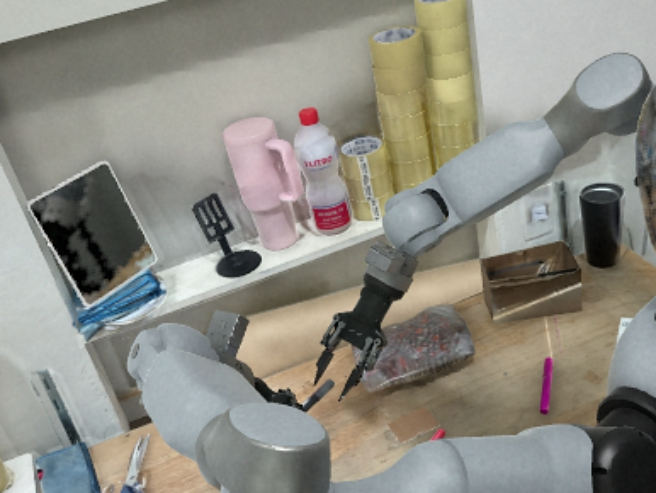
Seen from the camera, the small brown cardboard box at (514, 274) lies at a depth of 163 centimeters.
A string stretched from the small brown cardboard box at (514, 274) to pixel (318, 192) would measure 43 centimeters.
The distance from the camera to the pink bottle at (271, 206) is 152 centimeters.
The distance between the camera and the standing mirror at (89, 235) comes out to 145 centimeters.
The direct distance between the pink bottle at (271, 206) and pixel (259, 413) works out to 87 centimeters.
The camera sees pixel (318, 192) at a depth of 154 centimeters.
